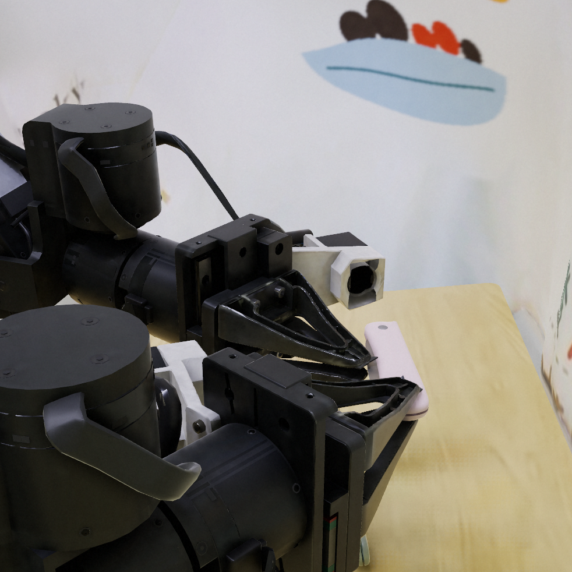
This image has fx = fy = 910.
Question: ok so point (265, 407) and point (136, 242), which one is further away from the camera in this shot
Use a full sentence.
Answer: Comparing point (265, 407) with point (136, 242), the object at greater depth is point (136, 242).

Question: So which is further, point (399, 536) or point (395, 363)? Use a full sentence.
Answer: Out of point (399, 536) and point (395, 363), the one further from the camera is point (399, 536).

Question: What is the depth value of point (116, 357)? Use a full sentence.
Answer: The distance from the camera to point (116, 357) is 272 mm.

Question: Estimate the camera's range to point (459, 437). Use a full sentence.
Answer: The camera is separated from point (459, 437) by 686 mm.

Question: Distance of point (70, 149) from the lens? Use a full sentence.
Answer: From where the picture was taken, point (70, 149) is about 491 mm away.

